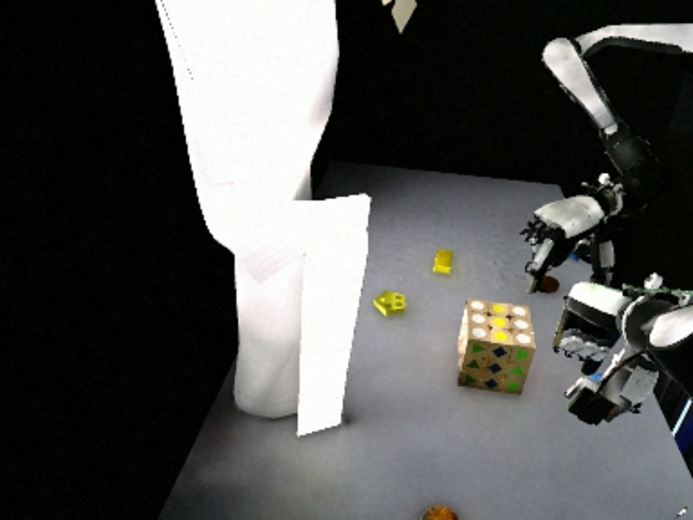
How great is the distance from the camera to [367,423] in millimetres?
649

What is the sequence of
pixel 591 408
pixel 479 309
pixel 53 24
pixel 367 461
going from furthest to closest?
pixel 53 24, pixel 479 309, pixel 367 461, pixel 591 408

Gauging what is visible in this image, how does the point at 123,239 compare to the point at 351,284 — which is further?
the point at 123,239

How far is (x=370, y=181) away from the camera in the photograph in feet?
4.126

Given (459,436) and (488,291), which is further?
(488,291)

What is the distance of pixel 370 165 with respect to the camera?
134.2 cm

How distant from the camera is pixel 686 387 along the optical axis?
38.4 cm

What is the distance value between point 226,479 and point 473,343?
0.338 metres

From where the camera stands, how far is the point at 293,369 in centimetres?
65.0

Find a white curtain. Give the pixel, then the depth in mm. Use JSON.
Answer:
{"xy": [298, 138], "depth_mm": 873}

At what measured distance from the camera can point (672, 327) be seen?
0.392 meters

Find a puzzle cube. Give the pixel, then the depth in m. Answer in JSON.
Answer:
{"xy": [502, 352], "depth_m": 0.657}

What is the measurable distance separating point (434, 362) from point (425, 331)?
6.8cm

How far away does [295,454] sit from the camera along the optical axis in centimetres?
61.1

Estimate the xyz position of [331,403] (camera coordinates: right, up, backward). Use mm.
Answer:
(-18, -178, -636)

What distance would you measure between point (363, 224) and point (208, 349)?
32.6 cm

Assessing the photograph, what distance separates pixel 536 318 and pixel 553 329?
33 millimetres

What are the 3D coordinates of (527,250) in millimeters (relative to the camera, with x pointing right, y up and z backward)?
(369, 20, -1014)

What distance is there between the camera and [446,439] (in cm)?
63.0
